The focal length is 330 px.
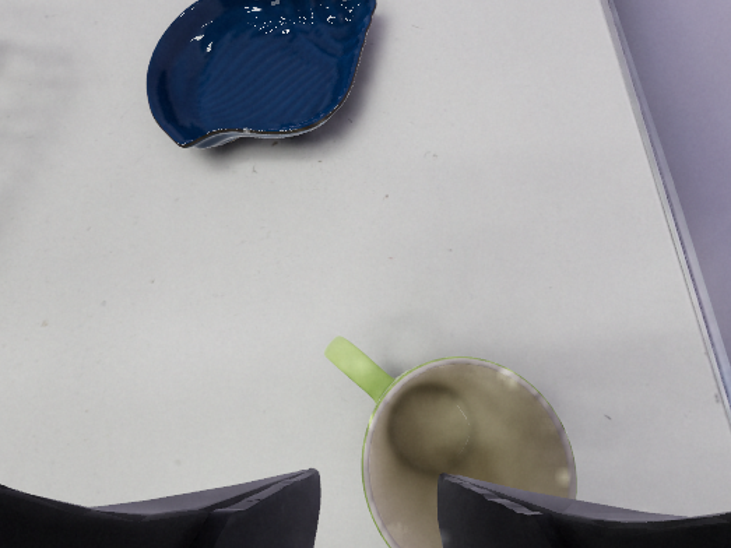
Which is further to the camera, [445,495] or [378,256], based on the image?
[378,256]

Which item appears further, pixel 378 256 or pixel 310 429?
pixel 378 256

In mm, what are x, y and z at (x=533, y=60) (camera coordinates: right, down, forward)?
(155, -191, 308)

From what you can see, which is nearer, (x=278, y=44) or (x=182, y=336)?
(x=182, y=336)

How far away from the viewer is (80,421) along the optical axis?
0.233 metres

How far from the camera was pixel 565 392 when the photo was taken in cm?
22.3

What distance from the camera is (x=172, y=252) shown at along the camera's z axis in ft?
0.879

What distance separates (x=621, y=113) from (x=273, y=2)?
32.0cm

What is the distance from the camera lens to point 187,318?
0.825 feet

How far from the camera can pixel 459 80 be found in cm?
30.5

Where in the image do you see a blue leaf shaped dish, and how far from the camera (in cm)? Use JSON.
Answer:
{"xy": [298, 32], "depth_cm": 31.7}

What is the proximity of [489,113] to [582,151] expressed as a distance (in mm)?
83

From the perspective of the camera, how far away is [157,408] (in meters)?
0.233

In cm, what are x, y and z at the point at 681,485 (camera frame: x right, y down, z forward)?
(20.7, 14.0, 20.2)

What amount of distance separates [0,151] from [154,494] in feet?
1.024

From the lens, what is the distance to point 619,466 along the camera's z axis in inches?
8.16

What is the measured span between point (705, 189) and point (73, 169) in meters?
0.542

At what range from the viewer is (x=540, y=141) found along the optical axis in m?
0.283
